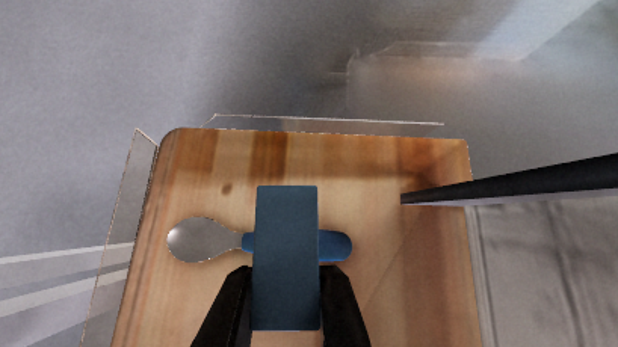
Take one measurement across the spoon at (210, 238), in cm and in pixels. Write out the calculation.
Actual span ≈ 2.8 cm
Edges: (210, 219), (210, 259)
Apparent span = 259 − 219 = 40 px
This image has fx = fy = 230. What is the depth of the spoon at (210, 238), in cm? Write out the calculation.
Distance from the camera = focal length × actual span ÷ apparent span = 230 × 2.8 ÷ 40 = 16.1 cm
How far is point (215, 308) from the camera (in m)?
0.087
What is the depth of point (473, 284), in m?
0.164
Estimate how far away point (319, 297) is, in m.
0.098
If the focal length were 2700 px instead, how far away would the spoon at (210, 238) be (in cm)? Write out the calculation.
Distance from the camera = focal length × actual span ÷ apparent span = 2700 × 2.8 ÷ 40 = 189.0 cm
